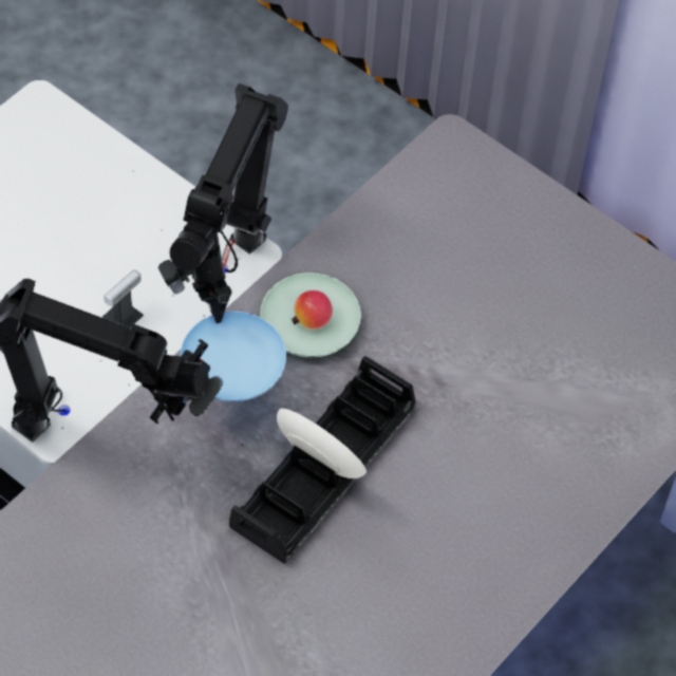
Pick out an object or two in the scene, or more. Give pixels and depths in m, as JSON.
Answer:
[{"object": "black plate rack", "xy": [289, 492], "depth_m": 3.878}, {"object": "white plate", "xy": [312, 442], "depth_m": 3.750}, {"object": "red pomegranate", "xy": [310, 312], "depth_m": 4.036}]

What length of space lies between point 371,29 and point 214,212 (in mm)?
1682

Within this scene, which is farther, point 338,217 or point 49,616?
point 338,217

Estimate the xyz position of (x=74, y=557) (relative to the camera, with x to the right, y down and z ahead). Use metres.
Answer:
(-0.490, 0.407, 3.800)

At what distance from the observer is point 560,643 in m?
4.575

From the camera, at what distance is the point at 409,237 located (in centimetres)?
424.1

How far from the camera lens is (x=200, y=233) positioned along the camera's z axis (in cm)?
378.0

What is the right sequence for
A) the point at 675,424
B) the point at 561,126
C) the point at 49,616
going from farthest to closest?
the point at 561,126 → the point at 675,424 → the point at 49,616

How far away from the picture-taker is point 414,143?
4.382 metres

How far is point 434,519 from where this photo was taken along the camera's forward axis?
3.873m

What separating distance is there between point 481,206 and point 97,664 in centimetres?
128.9

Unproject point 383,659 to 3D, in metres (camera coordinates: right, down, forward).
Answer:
(0.083, 0.583, 3.708)

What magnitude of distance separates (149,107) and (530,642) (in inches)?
70.46

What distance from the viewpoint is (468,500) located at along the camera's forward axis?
3.899 metres

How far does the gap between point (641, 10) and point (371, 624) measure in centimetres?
165.4

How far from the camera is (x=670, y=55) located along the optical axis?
4.642 m

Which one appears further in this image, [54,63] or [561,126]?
[54,63]

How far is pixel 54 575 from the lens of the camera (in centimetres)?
377.7
